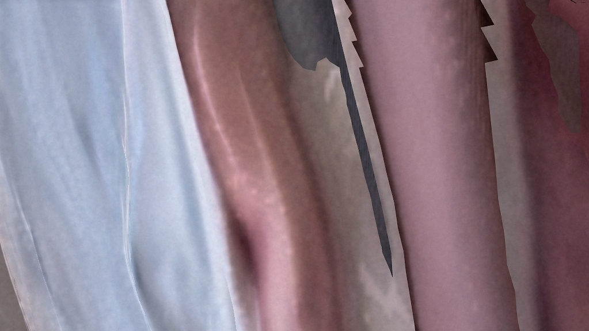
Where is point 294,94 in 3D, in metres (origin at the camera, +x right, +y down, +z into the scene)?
(0.000, -0.012, 0.112)

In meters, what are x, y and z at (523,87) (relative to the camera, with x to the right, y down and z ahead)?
(0.031, -0.011, 0.093)

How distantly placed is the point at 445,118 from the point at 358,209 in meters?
0.023

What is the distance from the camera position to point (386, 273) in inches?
4.43

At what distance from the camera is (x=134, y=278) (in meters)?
0.161

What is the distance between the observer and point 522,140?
0.304 feet

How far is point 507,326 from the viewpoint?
98 mm

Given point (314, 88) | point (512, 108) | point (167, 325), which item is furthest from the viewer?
point (167, 325)

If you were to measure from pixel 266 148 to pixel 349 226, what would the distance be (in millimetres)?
19

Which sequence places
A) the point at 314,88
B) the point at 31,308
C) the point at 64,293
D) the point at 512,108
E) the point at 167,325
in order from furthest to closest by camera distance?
the point at 31,308
the point at 64,293
the point at 167,325
the point at 314,88
the point at 512,108

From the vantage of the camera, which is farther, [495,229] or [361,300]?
[361,300]

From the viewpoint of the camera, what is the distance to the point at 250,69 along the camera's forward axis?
0.108m

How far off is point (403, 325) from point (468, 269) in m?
0.019

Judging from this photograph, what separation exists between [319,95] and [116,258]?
0.305 ft

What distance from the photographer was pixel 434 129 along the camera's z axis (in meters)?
0.098

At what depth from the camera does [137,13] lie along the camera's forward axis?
0.117 meters

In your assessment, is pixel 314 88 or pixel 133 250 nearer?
pixel 314 88

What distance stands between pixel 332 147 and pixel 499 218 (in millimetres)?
30

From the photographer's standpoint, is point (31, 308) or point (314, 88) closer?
point (314, 88)

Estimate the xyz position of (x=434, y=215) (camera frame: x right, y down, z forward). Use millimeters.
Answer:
(21, 8, 103)

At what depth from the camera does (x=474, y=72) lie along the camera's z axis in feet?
0.297

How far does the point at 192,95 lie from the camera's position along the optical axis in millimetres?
110
